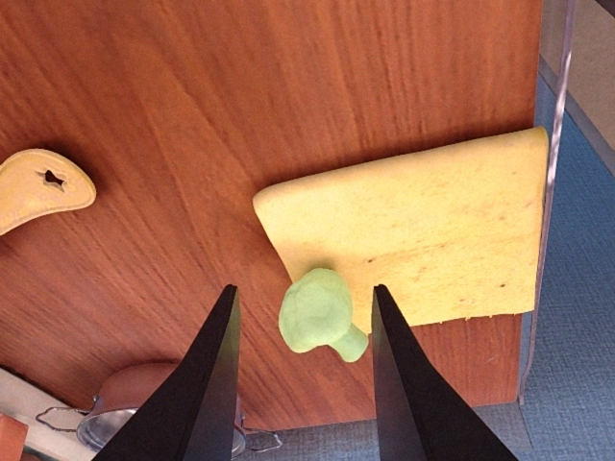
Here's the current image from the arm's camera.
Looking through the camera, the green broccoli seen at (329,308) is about 17.1 cm away.
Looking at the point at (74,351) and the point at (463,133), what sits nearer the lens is the point at (463,133).
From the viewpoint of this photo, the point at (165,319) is 23.9 cm away.
